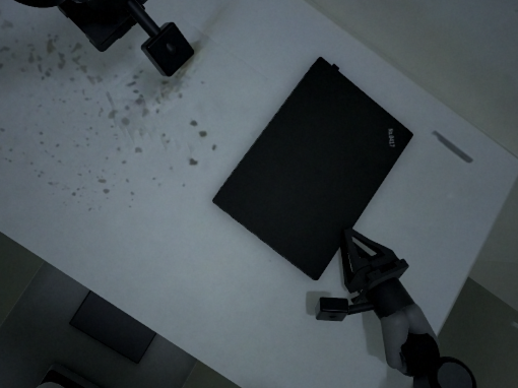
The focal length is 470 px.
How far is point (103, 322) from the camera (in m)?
1.167
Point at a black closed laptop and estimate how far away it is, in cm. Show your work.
Location: (324, 142)
Endpoints: (264, 128), (367, 204)
Size in pixels = sqrt((367 - 264)^2 + (204 - 128)^2) = 128 px
Real size ≈ 21.2 cm
Depth = focal length * real size / size in pixels = 470 * 21.2 / 128 = 77.8 cm
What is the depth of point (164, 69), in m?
0.506
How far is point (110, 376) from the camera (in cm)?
116.4
